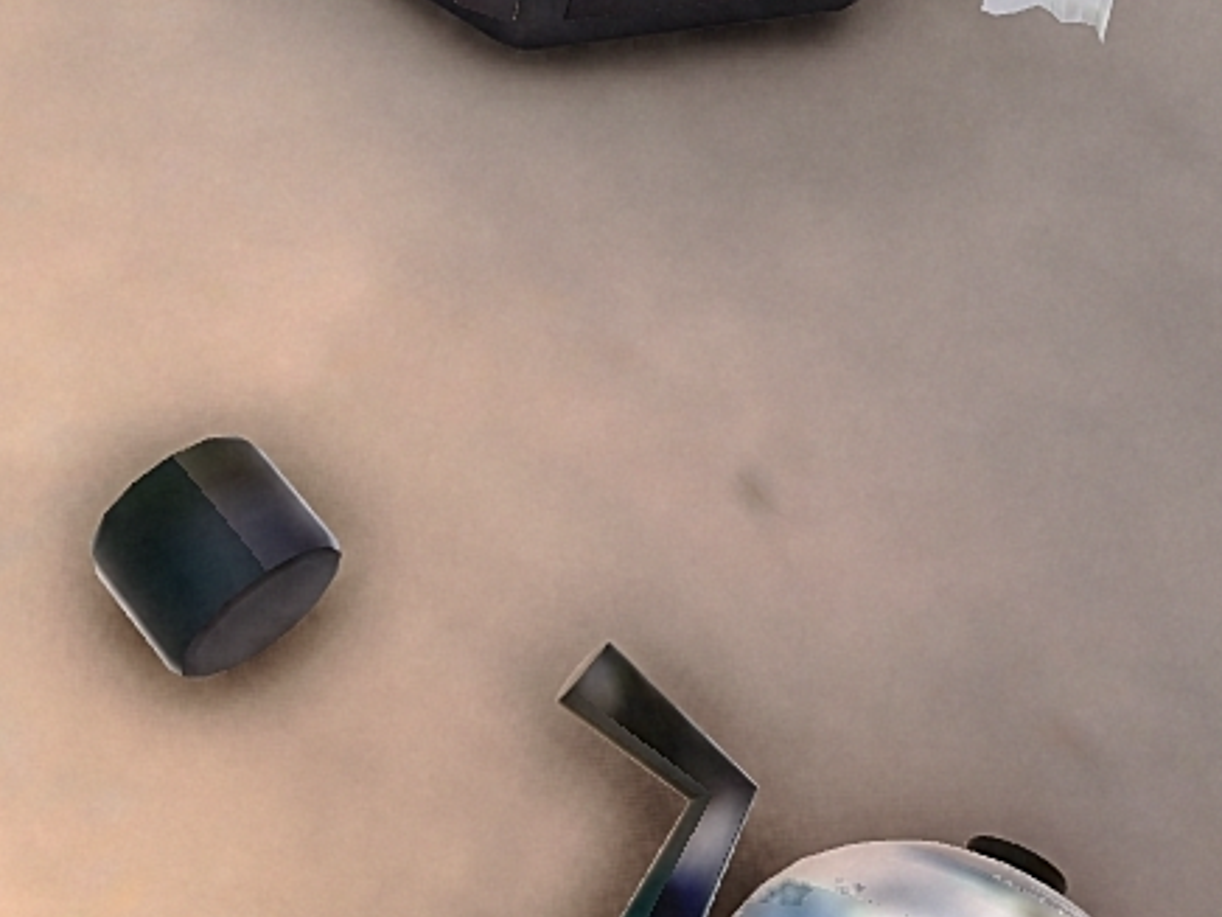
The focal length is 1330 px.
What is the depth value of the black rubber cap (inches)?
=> roughly 4 inches
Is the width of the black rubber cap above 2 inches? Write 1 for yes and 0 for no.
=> 0
